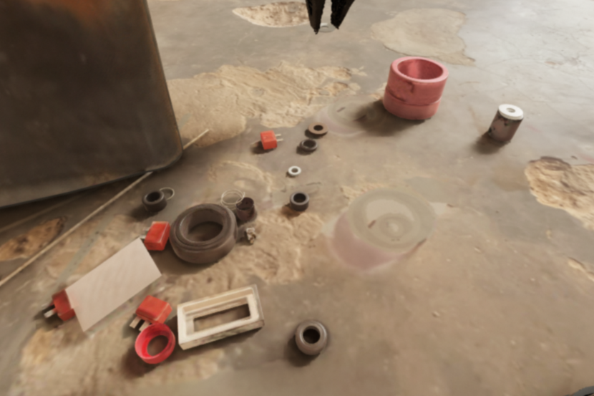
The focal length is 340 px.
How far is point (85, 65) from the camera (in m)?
0.257
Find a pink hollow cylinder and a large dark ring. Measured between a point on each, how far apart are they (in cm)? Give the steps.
Pink hollow cylinder: pixel (427, 110), depth ≈ 41.5 cm
Large dark ring: pixel (223, 242), depth ≈ 27.4 cm
Difference across the image ≈ 25.9 cm
Depth difference = 41.5 - 27.4 = 14.1 cm
Total distance = √(difference across the image² + depth difference²) = √(25.9² + 14.1²) = 29.5 cm
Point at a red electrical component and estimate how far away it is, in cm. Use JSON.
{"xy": [156, 310], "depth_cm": 23.7}
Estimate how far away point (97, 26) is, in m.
0.242
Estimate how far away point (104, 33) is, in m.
0.247
